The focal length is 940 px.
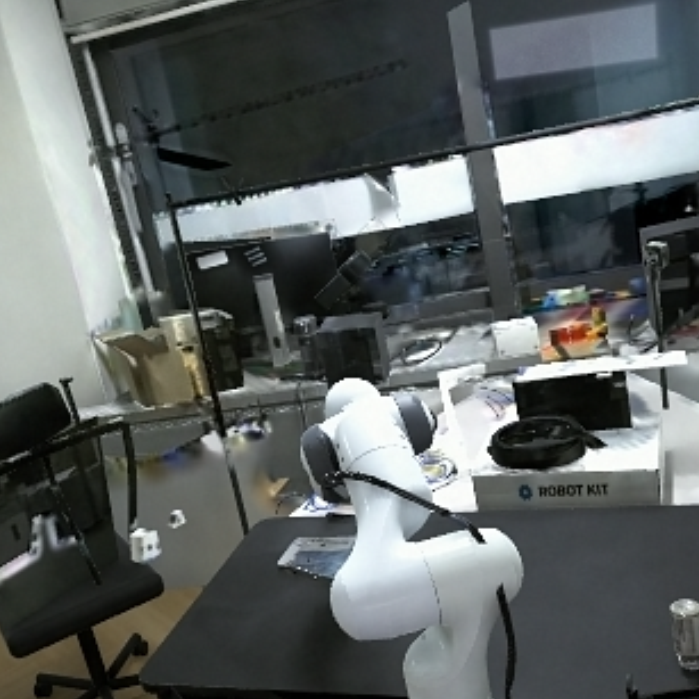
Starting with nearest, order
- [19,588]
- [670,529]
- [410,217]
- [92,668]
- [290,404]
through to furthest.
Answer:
[670,529] < [19,588] < [92,668] < [290,404] < [410,217]

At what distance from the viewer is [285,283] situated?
3.569m

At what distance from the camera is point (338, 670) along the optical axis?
173.7cm

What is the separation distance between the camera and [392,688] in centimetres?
165.6

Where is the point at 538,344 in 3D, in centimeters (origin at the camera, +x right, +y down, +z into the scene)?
(62.9, -1.4, 318.2)

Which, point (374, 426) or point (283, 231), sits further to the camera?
point (283, 231)

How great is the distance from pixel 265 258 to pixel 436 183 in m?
0.694

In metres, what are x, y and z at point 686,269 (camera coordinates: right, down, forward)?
(1.044, -0.246, 2.998)

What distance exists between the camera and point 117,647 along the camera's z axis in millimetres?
3344

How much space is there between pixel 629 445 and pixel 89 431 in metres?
1.464

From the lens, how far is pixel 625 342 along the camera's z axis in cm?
311.9

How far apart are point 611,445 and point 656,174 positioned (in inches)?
58.50

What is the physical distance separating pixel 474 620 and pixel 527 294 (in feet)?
8.249

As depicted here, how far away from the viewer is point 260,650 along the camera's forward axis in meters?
1.849

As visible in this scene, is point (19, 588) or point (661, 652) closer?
point (661, 652)

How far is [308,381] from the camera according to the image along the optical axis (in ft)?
11.142

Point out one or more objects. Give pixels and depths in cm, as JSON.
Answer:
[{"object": "black coiled strap", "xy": [533, 438], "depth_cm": 233.1}, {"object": "white cardboard box", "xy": [627, 458], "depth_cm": 216.6}, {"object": "office chair", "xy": [51, 504], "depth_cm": 271.7}]

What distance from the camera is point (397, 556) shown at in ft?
3.955
